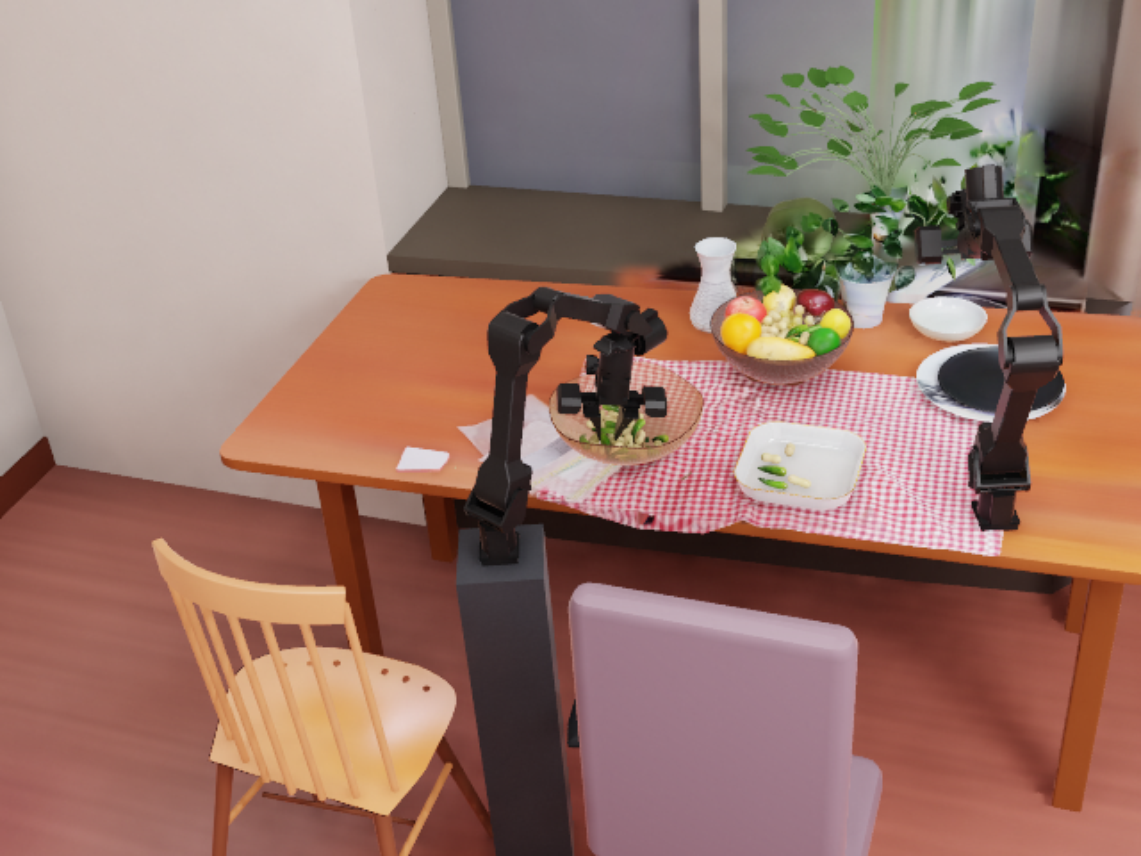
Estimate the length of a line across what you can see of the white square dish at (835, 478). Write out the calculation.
Actual size ≈ 20.1 cm
Edge pixels: (740, 456), (859, 473)
Size in the image = sqrt((859 - 740)^2 + (473 - 456)^2) = 120 px
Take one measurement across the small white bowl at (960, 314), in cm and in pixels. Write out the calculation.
Actual size ≈ 14.0 cm
Edge pixels: (911, 320), (985, 320)
Size in the image = 985 - 911 = 74 px
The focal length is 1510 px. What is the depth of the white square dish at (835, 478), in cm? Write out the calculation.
Distance = focal length * actual size / size in the image = 1510 * 20.1 / 120 = 252.9 cm
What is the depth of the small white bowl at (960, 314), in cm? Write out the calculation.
Distance = focal length * actual size / size in the image = 1510 * 14.0 / 74 = 285.7 cm
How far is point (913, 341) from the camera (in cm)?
289.7
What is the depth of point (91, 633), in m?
3.475
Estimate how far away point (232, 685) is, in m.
2.317
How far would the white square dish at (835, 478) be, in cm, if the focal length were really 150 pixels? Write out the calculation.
Distance = focal length * actual size / size in the image = 150 * 20.1 / 120 = 25.1 cm
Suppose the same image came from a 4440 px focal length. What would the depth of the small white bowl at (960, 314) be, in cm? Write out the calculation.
Distance = focal length * actual size / size in the image = 4440 * 14.0 / 74 = 840.0 cm
